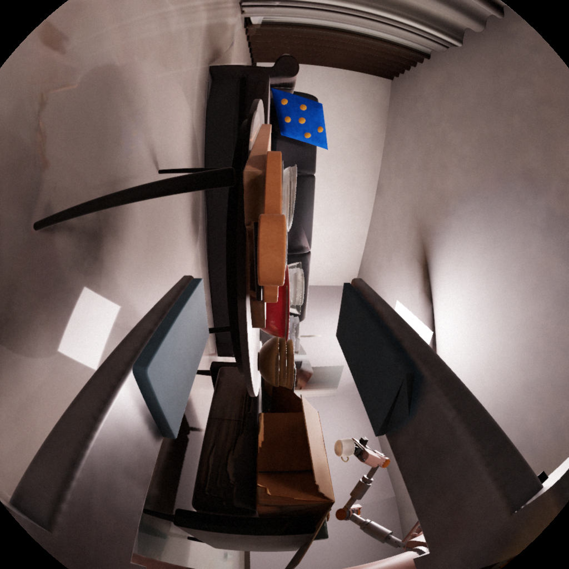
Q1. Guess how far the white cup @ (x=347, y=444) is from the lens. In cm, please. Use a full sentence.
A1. From where the picture was taken, the white cup @ (x=347, y=444) is about 69.6 cm away.

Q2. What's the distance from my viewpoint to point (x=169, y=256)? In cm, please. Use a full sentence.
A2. Point (x=169, y=256) has a depth from the camera of 104.4 cm.

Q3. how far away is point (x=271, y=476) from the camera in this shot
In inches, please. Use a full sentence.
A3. The depth of point (x=271, y=476) is 24.9 in.

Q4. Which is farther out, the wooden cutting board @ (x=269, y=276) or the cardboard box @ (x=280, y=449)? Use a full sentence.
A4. Seen from the camera, of the wooden cutting board @ (x=269, y=276) and the cardboard box @ (x=280, y=449) the further one is the cardboard box.

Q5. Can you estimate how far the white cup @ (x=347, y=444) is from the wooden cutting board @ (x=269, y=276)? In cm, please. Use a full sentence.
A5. The vector from the wooden cutting board @ (x=269, y=276) to the white cup @ (x=347, y=444) has a length of 81.4 cm.

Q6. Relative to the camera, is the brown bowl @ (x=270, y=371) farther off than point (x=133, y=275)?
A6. nope

